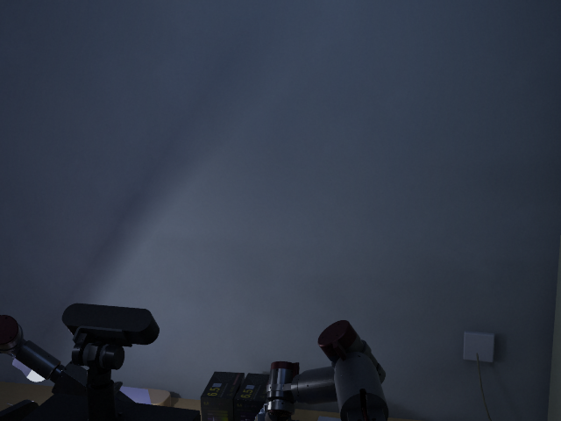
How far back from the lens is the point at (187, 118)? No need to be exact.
approx. 2.2 m

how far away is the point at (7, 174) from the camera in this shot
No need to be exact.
approx. 2.4 m

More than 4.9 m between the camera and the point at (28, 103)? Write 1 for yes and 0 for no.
0

